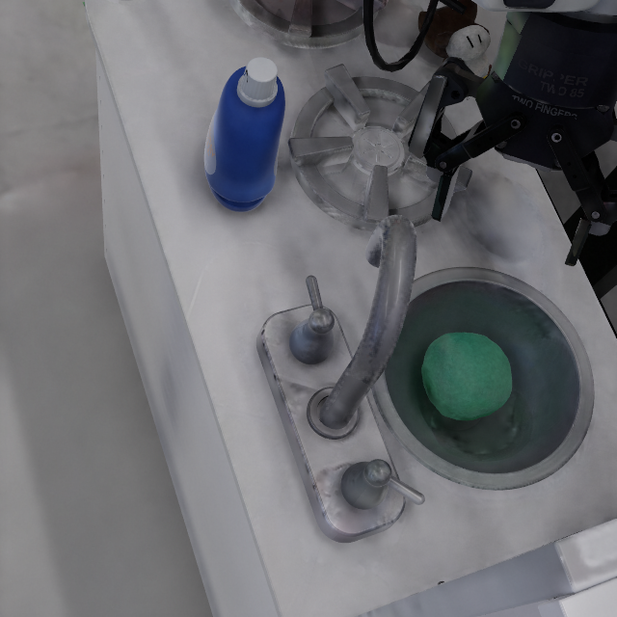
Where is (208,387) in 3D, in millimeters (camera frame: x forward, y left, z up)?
(610, 66, -52)

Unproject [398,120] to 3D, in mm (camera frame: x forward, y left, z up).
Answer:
(695, -68, 142)

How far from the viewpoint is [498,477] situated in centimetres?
62.0

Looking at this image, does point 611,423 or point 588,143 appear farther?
point 611,423

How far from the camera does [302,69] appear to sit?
72.5 cm

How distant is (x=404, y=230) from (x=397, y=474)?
17.7 cm

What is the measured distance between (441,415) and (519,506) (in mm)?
106

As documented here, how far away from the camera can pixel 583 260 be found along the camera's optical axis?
103.9 centimetres

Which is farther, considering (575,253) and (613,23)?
(575,253)

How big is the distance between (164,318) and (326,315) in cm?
23.5

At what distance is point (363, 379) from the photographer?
509mm

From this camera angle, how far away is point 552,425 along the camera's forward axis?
671 millimetres

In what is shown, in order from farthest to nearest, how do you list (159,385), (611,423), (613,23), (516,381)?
(159,385)
(516,381)
(611,423)
(613,23)

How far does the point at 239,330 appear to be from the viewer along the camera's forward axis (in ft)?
2.067

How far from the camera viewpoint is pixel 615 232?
973 mm

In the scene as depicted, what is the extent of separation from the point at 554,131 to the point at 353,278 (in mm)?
183

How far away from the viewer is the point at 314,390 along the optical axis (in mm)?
602
